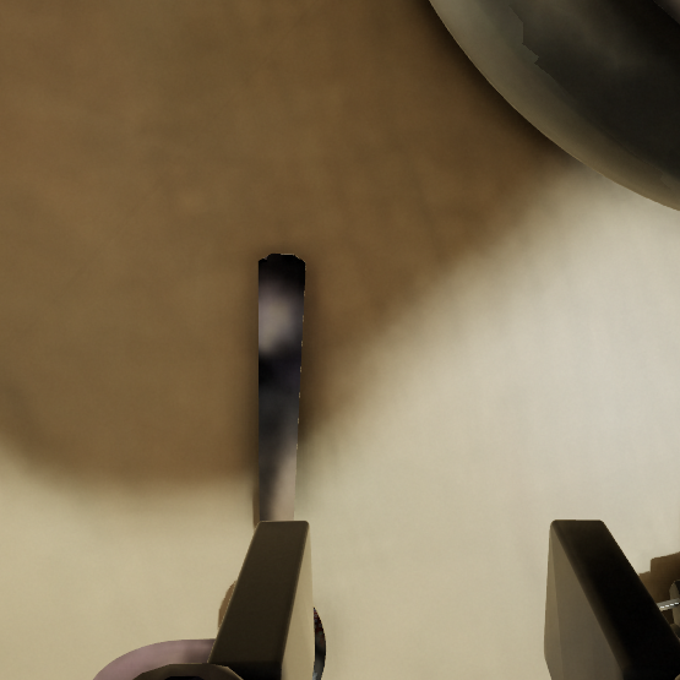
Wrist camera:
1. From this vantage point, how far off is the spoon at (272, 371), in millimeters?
approx. 226 mm
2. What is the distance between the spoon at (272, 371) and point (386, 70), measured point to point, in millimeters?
approx. 87 mm
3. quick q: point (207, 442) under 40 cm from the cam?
yes
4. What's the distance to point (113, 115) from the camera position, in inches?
approx. 8.7 in
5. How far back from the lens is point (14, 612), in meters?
approx. 0.252 m
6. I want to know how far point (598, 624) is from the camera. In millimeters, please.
approx. 80 mm
